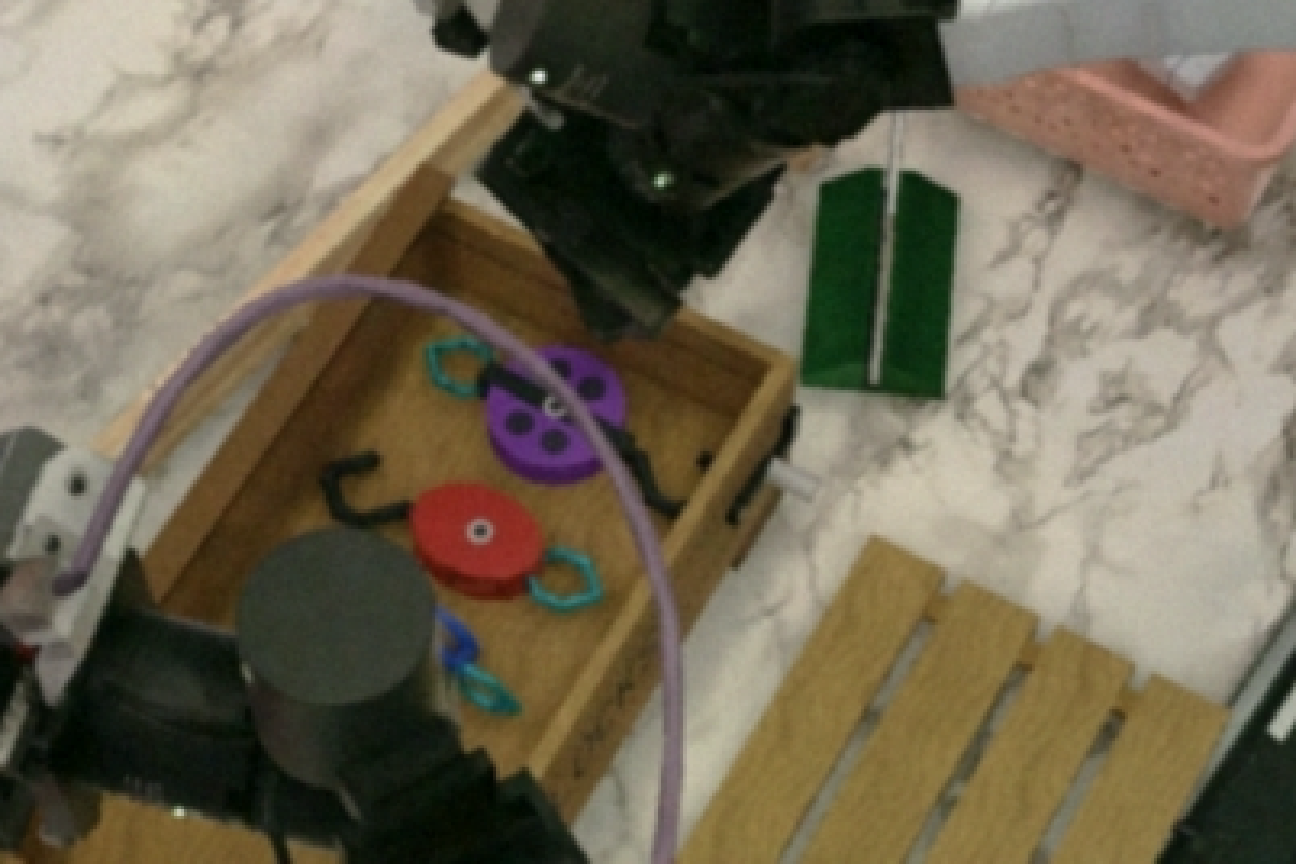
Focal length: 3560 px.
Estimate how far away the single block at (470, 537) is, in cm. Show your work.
Actual size ≈ 13.5 cm
Edges: (329, 466), (598, 601)
Size in the image = √((598 - 329)² + (601 - 466)²) = 301 px
Depth = focal length × actual size / size in the image = 3560 × 13.5 / 301 = 159.7 cm
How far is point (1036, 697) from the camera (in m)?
1.564
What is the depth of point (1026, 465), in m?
1.644
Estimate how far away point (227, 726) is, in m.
1.034
